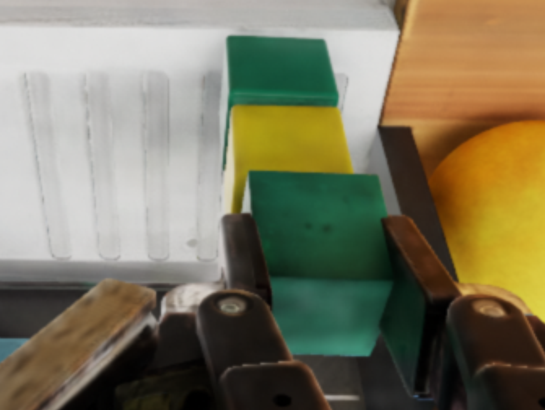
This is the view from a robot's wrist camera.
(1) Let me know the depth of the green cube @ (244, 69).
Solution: 8.3 inches
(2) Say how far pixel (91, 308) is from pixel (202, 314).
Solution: 0.7 inches
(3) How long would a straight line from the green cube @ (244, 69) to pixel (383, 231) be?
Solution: 2.8 inches
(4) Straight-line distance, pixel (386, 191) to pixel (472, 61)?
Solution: 1.8 inches
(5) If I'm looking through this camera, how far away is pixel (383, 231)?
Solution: 6.5 inches
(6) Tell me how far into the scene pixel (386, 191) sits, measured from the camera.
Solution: 9.6 inches
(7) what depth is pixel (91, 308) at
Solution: 4.5 inches
